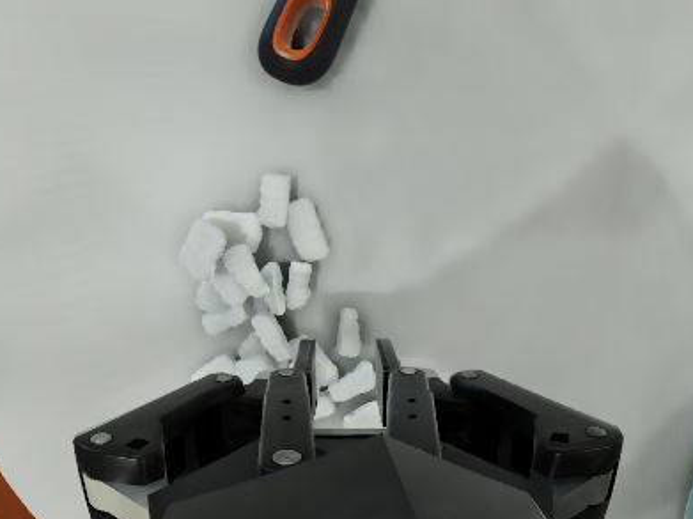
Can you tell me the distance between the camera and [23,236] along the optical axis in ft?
0.815

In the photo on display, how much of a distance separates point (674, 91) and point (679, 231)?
81mm

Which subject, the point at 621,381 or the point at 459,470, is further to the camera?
the point at 621,381

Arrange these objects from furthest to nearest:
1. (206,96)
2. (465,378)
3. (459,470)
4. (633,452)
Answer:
1. (633,452)
2. (206,96)
3. (465,378)
4. (459,470)

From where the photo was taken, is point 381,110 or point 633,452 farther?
point 633,452

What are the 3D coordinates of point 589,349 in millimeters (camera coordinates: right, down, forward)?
(136, 51, 255)

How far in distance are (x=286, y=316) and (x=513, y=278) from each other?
0.118 m

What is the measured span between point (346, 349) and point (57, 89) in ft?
0.702

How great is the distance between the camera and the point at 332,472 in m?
0.062

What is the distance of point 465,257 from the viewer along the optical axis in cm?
24.8

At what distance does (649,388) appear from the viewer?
10.17 inches

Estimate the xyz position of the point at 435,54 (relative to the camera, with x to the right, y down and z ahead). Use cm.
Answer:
(4.5, -10.3, 23.4)

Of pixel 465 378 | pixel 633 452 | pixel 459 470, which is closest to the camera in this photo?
pixel 459 470

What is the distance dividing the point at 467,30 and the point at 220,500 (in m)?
0.239

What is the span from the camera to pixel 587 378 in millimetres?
257

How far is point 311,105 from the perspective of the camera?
0.238m

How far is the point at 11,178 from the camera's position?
244mm

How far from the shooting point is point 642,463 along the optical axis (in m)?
0.266

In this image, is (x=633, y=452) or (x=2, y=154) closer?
(x=2, y=154)

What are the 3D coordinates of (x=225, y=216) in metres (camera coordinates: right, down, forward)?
(-0.058, -0.020, 0.236)

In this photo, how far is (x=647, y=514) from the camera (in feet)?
0.892

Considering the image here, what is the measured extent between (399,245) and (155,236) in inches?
4.97

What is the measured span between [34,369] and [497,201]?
0.931 ft
